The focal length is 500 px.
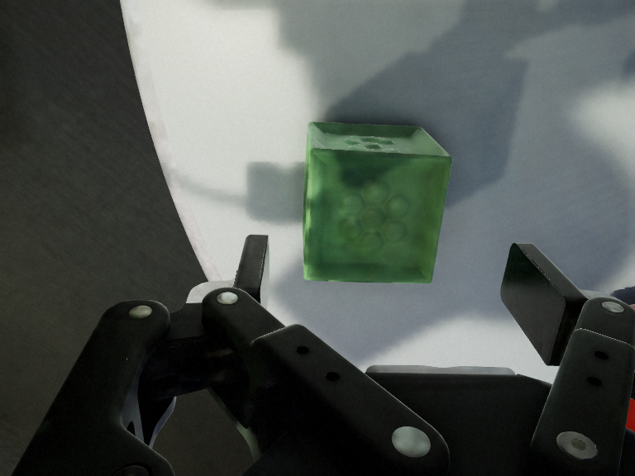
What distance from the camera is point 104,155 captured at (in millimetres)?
1308

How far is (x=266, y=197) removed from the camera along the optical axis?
24.7cm

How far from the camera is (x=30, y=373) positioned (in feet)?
5.22

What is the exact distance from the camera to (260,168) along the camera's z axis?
241 millimetres

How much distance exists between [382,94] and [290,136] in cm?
4.6

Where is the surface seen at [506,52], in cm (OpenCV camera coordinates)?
(8.4, -8.3, 22.2)

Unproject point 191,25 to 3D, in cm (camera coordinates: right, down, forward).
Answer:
(-5.4, -9.1, 21.3)

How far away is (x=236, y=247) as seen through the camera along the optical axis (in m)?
0.26

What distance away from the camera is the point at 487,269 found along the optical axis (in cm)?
26.9

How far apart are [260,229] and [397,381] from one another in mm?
168

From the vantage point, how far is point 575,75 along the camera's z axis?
0.746 ft

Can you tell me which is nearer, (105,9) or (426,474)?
(426,474)

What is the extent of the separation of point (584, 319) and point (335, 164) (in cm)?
10.3

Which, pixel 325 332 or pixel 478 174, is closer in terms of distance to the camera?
pixel 478 174

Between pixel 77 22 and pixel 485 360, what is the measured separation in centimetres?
124.4

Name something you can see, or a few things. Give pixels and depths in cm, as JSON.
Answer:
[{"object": "green block", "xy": [373, 197], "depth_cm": 19.4}]

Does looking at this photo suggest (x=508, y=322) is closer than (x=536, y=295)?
No

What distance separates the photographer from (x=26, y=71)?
121.5cm
